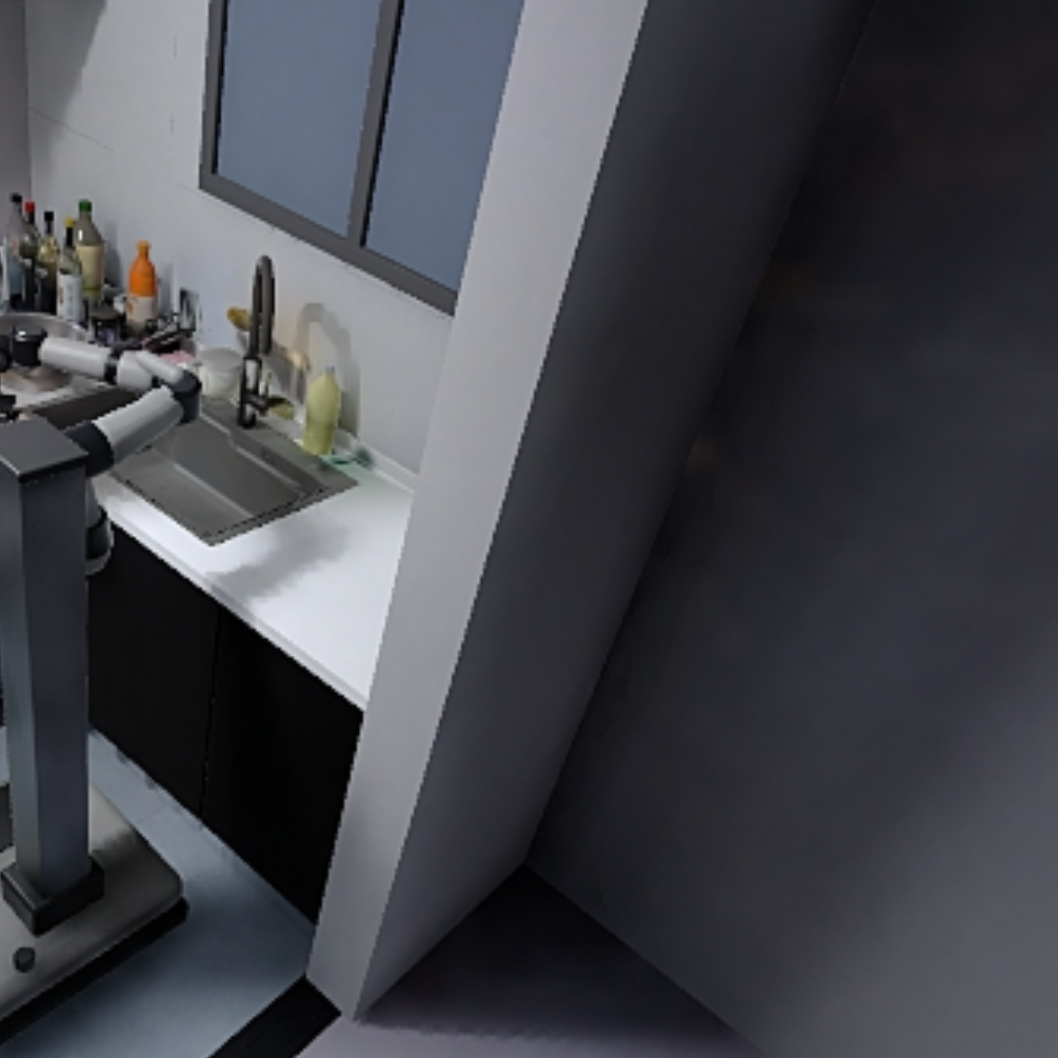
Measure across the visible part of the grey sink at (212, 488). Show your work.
Real span ~ 26.9 cm
Endpoints: (188, 527), (248, 432)
Span in pixels = sqrt((248 - 188)**2 + (527 - 432)**2) = 112 px
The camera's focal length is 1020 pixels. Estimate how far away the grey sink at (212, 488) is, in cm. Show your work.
Distance = focal length * real span / span in pixels = 1020 * 26.9 / 112 = 245.0 cm
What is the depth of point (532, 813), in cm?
235.7
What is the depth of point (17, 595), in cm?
149.5
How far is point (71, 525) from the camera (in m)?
1.462
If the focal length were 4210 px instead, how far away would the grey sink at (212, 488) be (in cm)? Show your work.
Distance = focal length * real span / span in pixels = 4210 * 26.9 / 112 = 1011.2 cm
